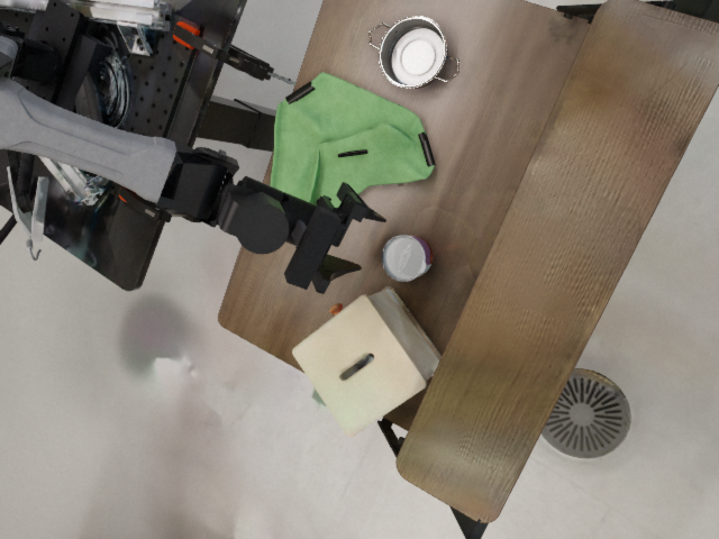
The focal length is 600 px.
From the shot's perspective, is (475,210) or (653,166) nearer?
(653,166)

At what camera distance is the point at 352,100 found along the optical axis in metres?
0.897

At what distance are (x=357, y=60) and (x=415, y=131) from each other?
0.473 ft

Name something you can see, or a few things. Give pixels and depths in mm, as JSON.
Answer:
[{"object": "wooden box", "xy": [388, 343], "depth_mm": 805}, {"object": "silver pot", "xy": [426, 42], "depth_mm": 856}]

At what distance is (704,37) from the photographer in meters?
0.622

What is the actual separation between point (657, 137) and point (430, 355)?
0.413 meters

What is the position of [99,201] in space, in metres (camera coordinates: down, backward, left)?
(-0.116, -1.024, 0.443)

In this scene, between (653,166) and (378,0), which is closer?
(653,166)

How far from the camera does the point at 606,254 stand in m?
0.677

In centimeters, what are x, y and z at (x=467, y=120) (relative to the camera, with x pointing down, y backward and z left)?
(-20.9, -84.6, -15.3)

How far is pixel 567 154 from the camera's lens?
0.681m

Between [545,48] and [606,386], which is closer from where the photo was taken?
[545,48]

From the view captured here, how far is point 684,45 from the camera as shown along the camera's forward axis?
0.629m

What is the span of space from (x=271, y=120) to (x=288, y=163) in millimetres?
366

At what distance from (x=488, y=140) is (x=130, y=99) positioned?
22.38 inches

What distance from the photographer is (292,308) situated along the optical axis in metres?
0.979

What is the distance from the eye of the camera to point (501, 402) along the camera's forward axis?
0.737 metres

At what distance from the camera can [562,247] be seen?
693mm
